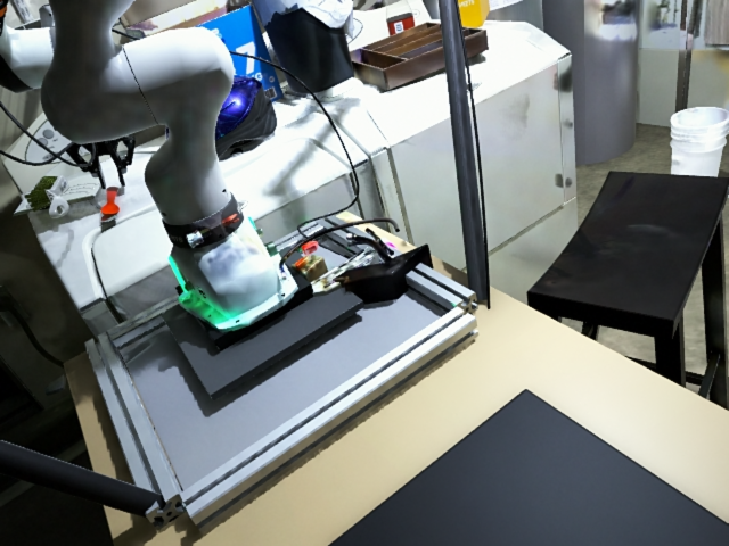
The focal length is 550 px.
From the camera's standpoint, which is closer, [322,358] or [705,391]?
[322,358]

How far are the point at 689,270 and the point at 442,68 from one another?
31.60 inches

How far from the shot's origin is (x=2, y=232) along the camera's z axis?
166.9 centimetres

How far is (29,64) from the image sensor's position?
3.031 ft

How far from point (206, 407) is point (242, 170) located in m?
0.60

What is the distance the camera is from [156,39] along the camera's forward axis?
0.72 metres

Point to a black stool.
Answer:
[673,236]

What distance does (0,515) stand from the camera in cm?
172.5

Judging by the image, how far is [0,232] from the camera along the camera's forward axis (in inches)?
65.55

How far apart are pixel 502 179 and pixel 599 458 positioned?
108.0 centimetres

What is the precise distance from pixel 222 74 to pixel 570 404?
61.3 centimetres

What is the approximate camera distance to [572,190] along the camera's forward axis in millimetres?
1709

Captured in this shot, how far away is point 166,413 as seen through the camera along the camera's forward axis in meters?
0.78

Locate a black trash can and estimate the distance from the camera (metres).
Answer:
[294, 31], 1.336 metres

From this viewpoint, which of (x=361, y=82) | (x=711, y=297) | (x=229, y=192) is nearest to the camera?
(x=229, y=192)

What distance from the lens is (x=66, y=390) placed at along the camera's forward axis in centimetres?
194.7

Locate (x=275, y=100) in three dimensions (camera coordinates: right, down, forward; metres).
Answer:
(-0.246, -0.474, 1.501)

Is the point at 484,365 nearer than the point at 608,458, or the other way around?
the point at 608,458

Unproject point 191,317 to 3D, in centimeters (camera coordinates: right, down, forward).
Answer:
(-28.6, 7.5, 90.5)
